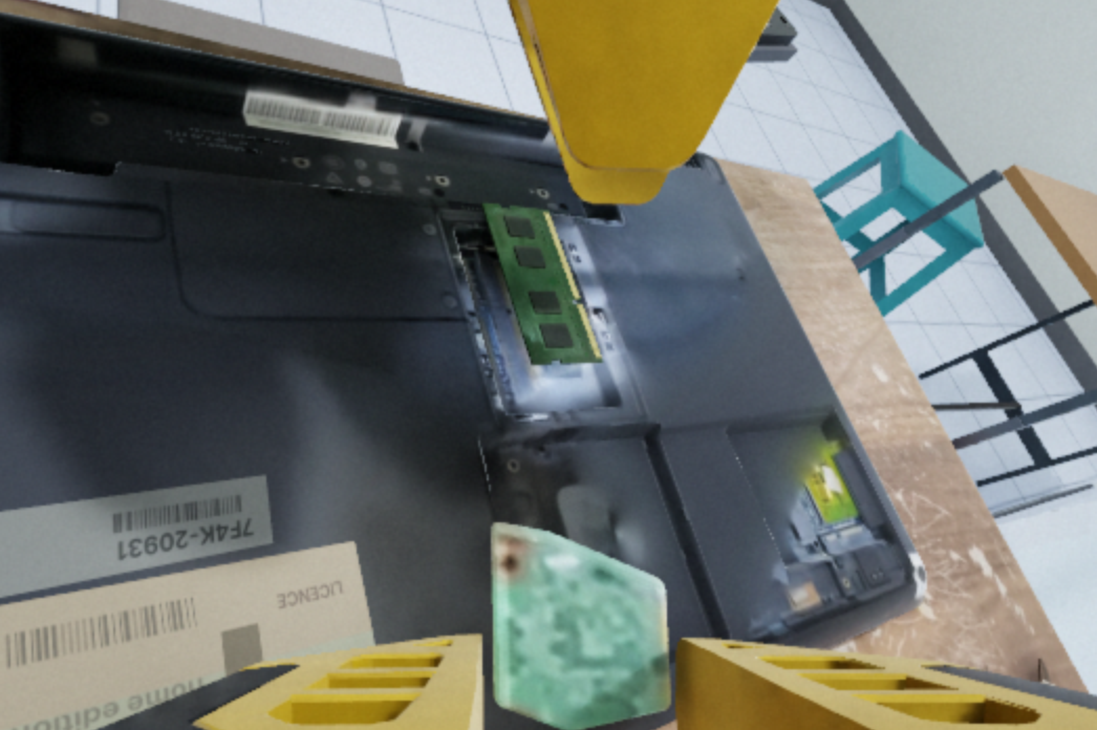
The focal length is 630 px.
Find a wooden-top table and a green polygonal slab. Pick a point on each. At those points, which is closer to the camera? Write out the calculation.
Wooden-top table: pixel (1087, 240), depth ≈ 88.0 cm
Green polygonal slab: pixel (605, 630), depth ≈ 9.3 cm
Comparison: 9.3 < 88.0
Closer: green polygonal slab
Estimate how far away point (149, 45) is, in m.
0.202
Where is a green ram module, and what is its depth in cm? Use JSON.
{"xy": [552, 313], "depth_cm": 22.4}
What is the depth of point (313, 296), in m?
0.185
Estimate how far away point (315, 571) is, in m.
0.149
